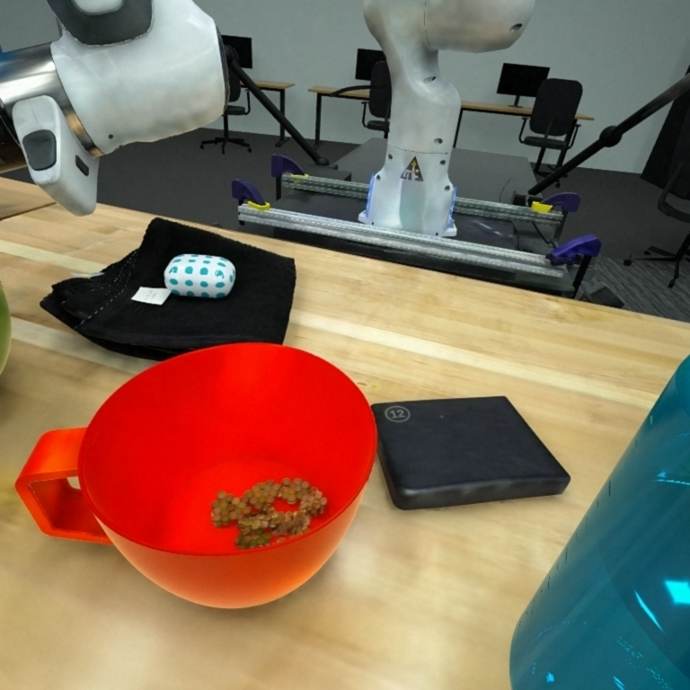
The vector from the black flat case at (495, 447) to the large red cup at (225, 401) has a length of 186 millimetres.
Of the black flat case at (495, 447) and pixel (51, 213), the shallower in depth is the black flat case at (495, 447).
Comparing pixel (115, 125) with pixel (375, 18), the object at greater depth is pixel (375, 18).
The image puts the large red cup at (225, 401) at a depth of 285 millimetres.
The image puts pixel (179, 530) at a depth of 252 millimetres.
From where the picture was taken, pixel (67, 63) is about 343 millimetres away.
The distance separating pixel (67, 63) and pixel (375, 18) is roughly 497 millimetres.
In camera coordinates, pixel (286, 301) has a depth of 442 millimetres.
